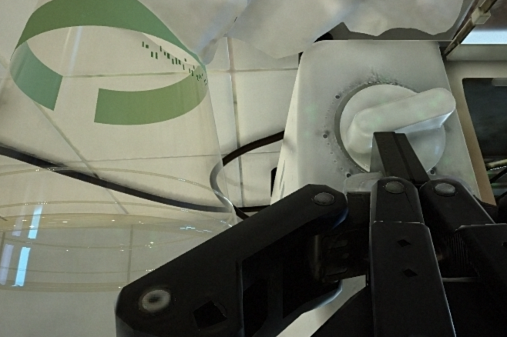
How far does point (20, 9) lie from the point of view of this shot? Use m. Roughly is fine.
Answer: Point (20, 9) has a depth from the camera of 0.20 metres.
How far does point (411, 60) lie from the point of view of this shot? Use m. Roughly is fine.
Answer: Point (411, 60) has a depth from the camera of 0.20 metres.
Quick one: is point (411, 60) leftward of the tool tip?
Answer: No.
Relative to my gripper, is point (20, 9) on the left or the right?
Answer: In this image, point (20, 9) sits on the gripper's left.
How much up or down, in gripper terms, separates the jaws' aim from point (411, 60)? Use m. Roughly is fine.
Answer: Aligning the fingers with point (411, 60), as seen in the wrist camera, takes a vertical move of 0.02 metres up.
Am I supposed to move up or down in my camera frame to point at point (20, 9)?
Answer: To aim directly at point (20, 9), the end effector must shift, in its own camera frame, up.
